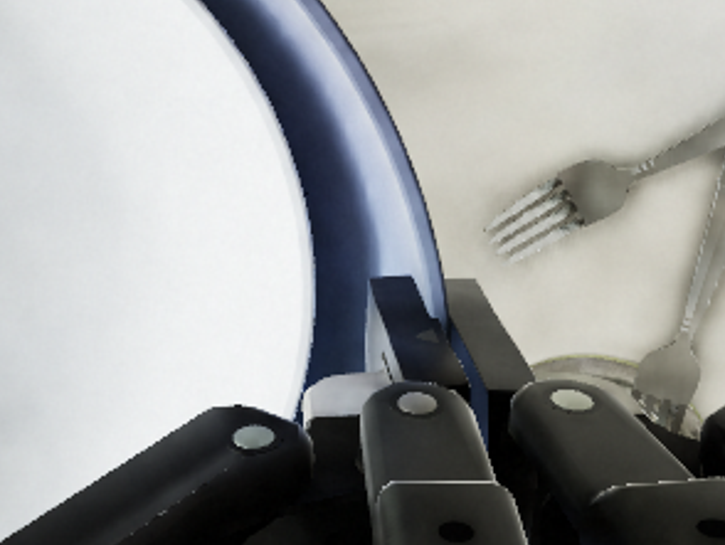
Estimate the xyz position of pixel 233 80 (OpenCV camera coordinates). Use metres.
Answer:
(-0.020, -0.030, 0.176)

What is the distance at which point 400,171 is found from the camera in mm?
148

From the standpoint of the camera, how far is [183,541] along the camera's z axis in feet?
0.34

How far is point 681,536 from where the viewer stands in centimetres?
9.8

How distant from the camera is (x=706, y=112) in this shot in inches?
20.36

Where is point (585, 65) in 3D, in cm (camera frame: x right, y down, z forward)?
(9.7, -9.1, 51.6)

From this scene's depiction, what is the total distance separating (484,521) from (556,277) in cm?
45.8

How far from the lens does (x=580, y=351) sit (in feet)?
1.83

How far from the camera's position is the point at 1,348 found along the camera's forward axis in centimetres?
22.1

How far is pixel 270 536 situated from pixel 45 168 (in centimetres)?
11.9

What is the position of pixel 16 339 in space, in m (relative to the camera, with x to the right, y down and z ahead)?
(-0.068, 0.013, 0.220)

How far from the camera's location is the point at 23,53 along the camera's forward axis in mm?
204

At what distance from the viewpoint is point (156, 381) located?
216mm

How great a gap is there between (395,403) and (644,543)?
34mm

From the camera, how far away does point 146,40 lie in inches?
7.46

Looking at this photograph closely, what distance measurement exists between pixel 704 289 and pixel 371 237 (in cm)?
37.2

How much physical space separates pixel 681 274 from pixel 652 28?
0.366 ft
